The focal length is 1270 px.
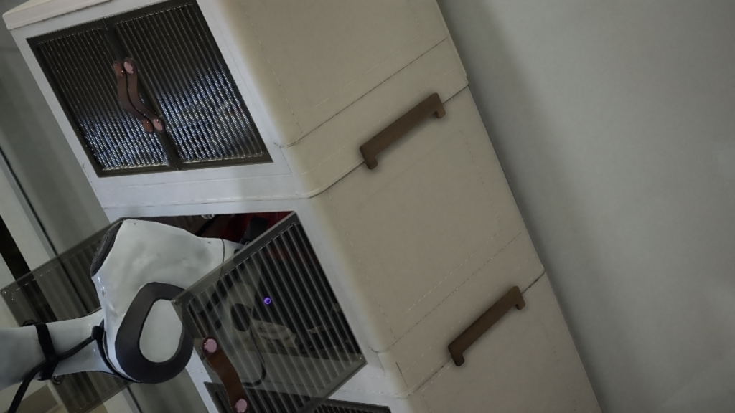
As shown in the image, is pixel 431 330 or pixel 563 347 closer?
pixel 431 330

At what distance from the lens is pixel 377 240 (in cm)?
144.1

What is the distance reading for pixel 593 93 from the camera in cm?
142.5

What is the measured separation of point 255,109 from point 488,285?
38.4 centimetres

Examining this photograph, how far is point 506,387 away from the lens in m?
1.57

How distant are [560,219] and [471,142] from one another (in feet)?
0.51

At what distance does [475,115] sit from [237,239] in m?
0.40

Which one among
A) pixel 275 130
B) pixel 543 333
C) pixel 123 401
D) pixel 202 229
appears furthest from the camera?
pixel 123 401

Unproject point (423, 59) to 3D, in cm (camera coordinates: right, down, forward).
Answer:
(6.5, -17.3, 149.3)

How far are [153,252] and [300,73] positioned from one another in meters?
0.26

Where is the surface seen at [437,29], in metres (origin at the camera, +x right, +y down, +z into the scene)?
(0.083, -0.210, 1.509)

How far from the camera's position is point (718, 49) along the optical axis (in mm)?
1256

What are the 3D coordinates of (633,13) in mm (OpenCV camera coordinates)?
(275, -199, 1318)

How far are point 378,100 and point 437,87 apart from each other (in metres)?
0.10

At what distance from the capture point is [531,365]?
5.246ft

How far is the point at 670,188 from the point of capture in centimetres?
141.0

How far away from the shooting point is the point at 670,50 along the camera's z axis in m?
1.30

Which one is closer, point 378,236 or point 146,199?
point 378,236

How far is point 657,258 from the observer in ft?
4.88

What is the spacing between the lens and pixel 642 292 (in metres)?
1.54

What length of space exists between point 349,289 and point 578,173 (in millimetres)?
315

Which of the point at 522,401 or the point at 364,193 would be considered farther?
the point at 522,401

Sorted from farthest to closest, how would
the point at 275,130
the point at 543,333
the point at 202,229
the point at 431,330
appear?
the point at 202,229 → the point at 543,333 → the point at 431,330 → the point at 275,130
